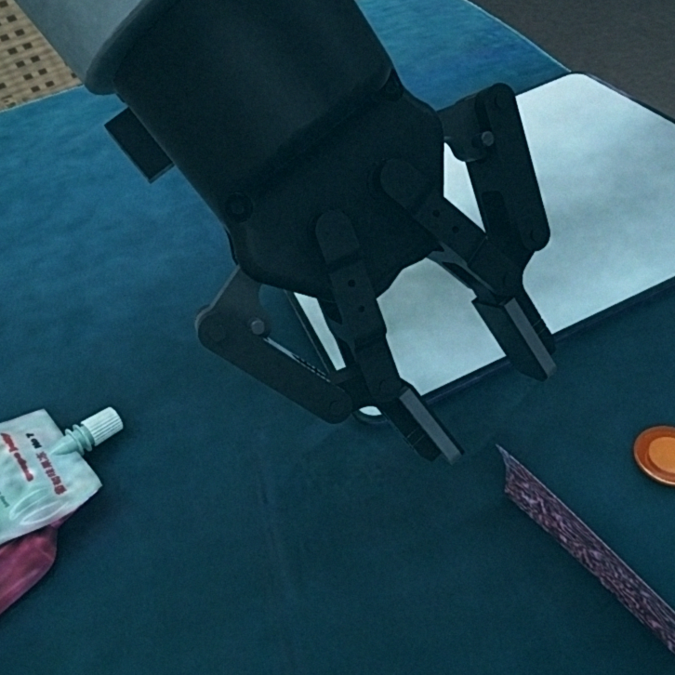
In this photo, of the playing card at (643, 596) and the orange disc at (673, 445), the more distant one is the orange disc.
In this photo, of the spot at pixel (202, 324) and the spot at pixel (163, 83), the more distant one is the spot at pixel (202, 324).
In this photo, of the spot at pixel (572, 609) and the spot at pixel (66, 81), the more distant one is the spot at pixel (66, 81).
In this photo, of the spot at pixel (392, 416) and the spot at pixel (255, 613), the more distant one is the spot at pixel (255, 613).
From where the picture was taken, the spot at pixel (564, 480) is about 27 centimeters away.
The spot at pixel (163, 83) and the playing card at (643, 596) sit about 23 centimeters from each other.
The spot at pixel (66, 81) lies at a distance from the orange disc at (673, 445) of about 96 centimeters.
